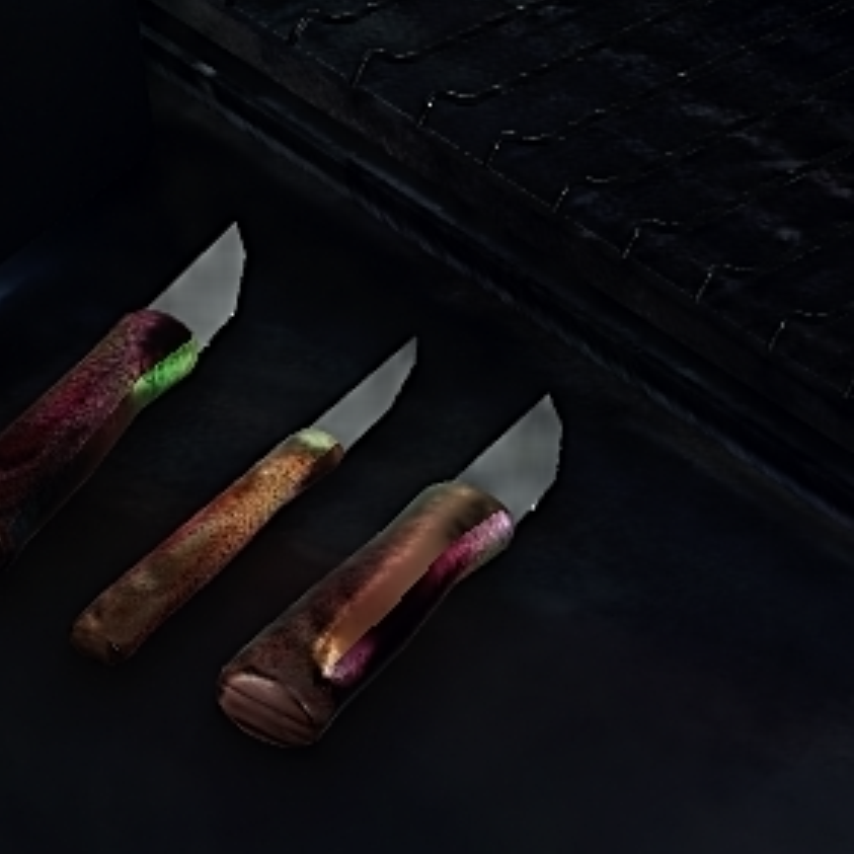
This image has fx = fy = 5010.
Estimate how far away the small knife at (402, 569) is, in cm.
129.3
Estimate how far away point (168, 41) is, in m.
1.483
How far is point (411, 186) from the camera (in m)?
1.447
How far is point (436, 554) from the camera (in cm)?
127.6
